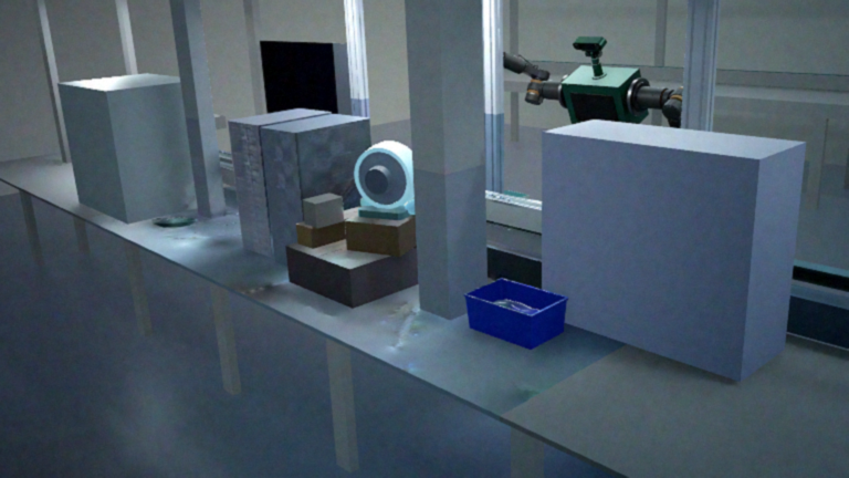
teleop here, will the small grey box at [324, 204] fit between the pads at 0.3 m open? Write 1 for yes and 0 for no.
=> 1
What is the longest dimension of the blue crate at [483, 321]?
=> 0.30 m
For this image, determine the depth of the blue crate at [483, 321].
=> 2.37 m
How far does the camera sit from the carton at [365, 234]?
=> 2.70 m
